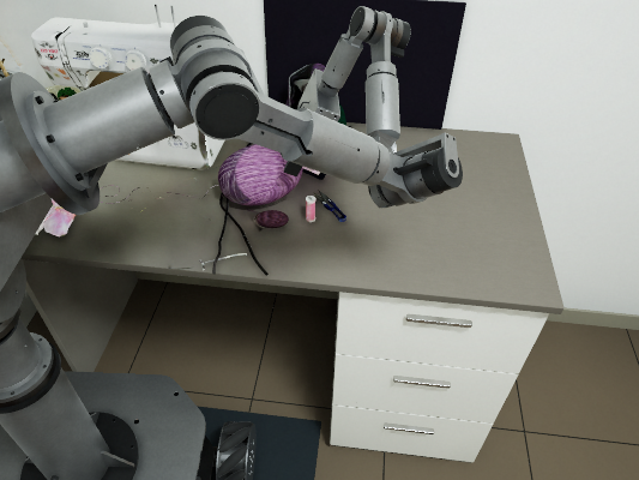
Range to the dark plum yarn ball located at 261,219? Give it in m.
1.10 metres.
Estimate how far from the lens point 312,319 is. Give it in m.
1.88 metres.
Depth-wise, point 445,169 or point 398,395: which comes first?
Point 445,169.
